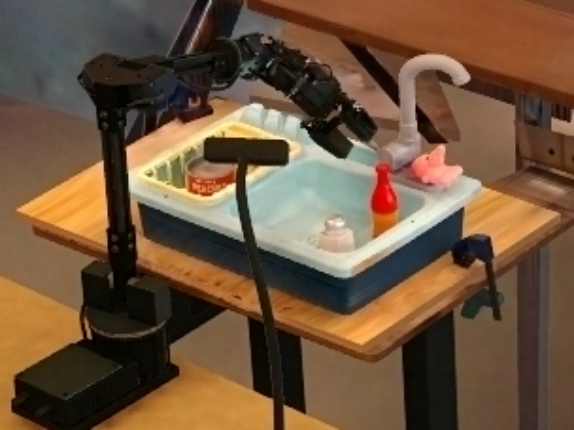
Operator: Tell me the distance between the camera and the gray faucet spout at x=408, y=127.
Robot: 362 centimeters
Operator: Estimate how far the spot at pixel x=284, y=178 lies from the pink toy at x=435, y=174 in the physical scene.
Robot: 21 centimeters
Operator: What's the camera depth reading for the dark blue clamp at x=467, y=248?
Robot: 359 centimeters
Operator: What's the camera depth reading for the yellow dish rack at x=227, y=127?
Robot: 379 centimeters
Operator: Please report the distance between the lens and the pink toy at x=435, y=174.
Robot: 359 centimeters
Operator: The spot at pixel x=444, y=347 — depth?
Robot: 375 centimeters
Operator: What distance is there between the yellow dish rack at x=227, y=127 and the dark blue clamp at x=467, y=248?
Robot: 39 centimeters
